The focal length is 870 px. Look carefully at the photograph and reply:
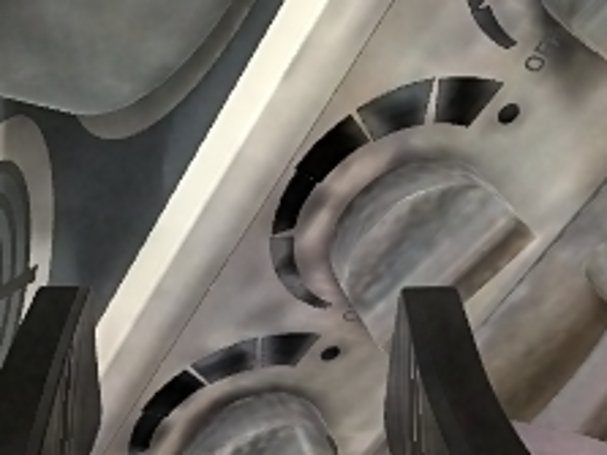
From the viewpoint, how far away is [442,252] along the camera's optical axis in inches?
7.09

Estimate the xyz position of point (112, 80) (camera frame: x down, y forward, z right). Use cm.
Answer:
(-2.7, 15.9, -3.5)

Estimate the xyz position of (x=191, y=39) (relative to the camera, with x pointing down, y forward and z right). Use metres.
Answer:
(-0.033, 0.154, -0.020)

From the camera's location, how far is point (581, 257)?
0.232 m

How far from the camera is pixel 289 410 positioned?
0.211 m

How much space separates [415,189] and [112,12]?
0.068 m

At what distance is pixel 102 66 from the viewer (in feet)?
0.508

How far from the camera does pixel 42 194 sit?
21.7cm

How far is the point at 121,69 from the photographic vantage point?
15.6 cm

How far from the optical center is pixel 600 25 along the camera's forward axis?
6.15 inches

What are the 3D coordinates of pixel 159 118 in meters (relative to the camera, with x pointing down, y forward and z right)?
(-0.022, 0.172, -0.029)

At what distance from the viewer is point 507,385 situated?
10.25 inches

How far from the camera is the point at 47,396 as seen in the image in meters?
0.084
